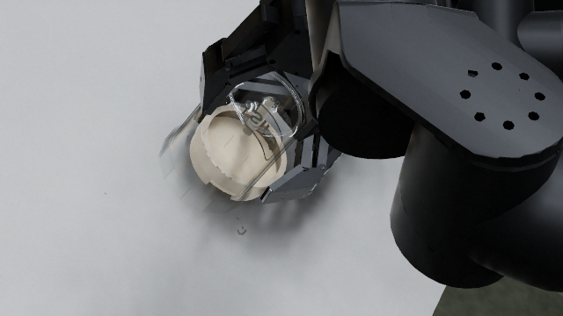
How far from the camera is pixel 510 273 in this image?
0.947 m

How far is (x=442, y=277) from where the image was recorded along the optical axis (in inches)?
38.33

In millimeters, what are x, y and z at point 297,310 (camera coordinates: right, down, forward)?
(14, 129, 1521)

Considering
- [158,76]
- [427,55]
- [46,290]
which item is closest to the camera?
[427,55]

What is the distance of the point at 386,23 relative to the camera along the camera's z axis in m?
0.929

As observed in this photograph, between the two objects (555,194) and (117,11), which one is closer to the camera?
(555,194)

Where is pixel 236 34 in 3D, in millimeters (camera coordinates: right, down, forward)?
(-32, -86, 1254)

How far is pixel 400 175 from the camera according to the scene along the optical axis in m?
0.967

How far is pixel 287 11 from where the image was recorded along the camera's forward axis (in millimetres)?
1224

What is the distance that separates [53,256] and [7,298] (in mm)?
63

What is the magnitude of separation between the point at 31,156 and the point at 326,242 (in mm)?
287

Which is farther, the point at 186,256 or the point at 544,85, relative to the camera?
the point at 186,256

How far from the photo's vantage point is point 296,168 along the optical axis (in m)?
1.520

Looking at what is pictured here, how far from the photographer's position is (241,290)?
149.9cm

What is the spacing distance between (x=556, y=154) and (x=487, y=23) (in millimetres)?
721

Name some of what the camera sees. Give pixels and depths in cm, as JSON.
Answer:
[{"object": "clear cup", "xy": [271, 111], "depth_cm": 130.5}]

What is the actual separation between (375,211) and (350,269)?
8.4 centimetres

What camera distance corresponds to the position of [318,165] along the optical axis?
153.3 cm
